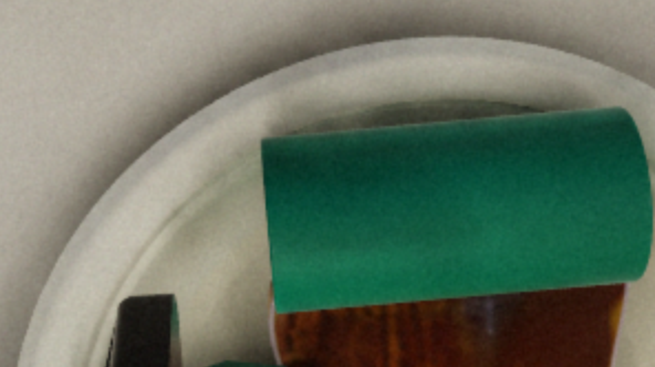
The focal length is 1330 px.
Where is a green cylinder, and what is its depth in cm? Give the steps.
Pixel: (364, 189)
Opposite edges: (268, 226), (650, 191)
Apparent size = sqrt((650 - 268)^2 + (226 - 191)^2) = 384 px
Actual size: about 5.9 cm
Distance from the camera = focal length * actual size / apparent size = 1330 * 5.9 / 384 = 20.4 cm
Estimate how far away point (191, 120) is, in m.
0.22
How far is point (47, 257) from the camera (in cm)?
24.5
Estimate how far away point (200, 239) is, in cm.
23.9
